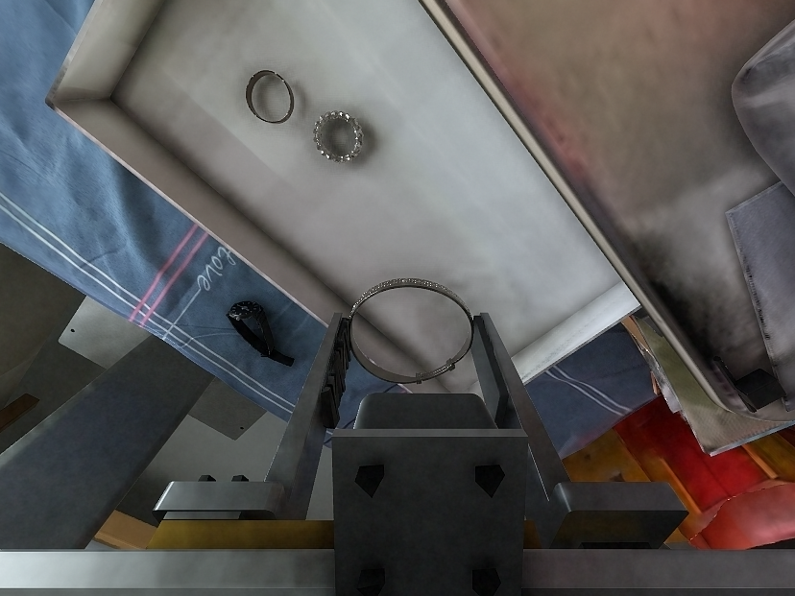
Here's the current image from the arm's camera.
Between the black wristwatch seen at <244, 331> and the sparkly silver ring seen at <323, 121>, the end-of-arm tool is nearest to the sparkly silver ring.
